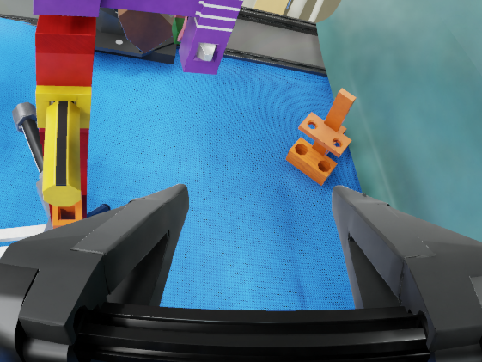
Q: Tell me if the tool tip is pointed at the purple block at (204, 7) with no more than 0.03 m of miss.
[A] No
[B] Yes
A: A
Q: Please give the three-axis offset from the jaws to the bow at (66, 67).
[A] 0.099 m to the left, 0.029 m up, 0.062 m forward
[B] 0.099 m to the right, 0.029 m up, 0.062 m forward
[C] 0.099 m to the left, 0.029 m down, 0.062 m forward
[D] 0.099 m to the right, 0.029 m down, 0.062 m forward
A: A
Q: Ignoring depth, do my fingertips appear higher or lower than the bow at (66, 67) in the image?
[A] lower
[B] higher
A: A
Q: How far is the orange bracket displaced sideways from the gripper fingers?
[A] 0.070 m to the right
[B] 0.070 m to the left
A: A
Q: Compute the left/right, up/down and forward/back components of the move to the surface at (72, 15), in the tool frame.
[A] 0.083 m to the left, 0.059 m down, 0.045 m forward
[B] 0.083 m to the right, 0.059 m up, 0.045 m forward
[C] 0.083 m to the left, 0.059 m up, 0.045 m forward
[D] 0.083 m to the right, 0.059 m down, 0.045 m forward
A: C
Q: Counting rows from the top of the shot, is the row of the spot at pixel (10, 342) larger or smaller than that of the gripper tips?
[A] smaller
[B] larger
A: B
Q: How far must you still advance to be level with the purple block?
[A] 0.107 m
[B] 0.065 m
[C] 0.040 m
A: B
